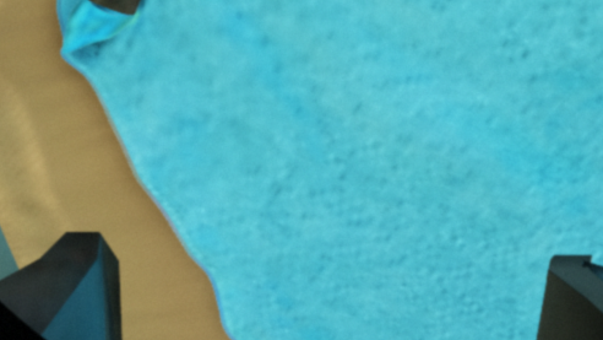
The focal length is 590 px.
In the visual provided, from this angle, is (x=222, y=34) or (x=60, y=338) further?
(x=222, y=34)

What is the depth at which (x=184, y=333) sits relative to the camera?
0.834 feet

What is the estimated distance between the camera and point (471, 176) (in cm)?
19.7

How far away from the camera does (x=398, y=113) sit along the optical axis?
7.72 inches

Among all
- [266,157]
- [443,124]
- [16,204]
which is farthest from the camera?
[16,204]

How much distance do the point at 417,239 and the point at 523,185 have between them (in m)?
0.04

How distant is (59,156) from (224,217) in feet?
0.24

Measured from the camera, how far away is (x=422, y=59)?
0.19 m

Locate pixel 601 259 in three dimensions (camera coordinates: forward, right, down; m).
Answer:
(0.195, 0.102, 0.030)

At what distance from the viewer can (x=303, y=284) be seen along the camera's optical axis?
229 mm

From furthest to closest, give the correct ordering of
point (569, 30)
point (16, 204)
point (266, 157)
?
point (16, 204) > point (266, 157) > point (569, 30)

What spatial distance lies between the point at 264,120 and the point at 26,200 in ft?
0.37

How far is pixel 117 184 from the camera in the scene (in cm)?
23.7

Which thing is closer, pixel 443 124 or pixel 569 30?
pixel 569 30

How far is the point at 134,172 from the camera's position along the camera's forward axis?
22.9cm

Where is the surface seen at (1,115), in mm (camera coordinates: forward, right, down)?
(240, -119, -22)

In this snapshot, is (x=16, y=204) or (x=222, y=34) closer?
(x=222, y=34)

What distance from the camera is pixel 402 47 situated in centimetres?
18.8

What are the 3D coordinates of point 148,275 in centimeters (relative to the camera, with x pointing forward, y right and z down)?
(24.9, -6.3, 4.3)

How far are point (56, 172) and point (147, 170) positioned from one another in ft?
0.14

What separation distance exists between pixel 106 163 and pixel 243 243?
0.205 feet

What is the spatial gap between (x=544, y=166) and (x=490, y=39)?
0.05 metres

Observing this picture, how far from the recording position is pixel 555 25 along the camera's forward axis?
0.571ft
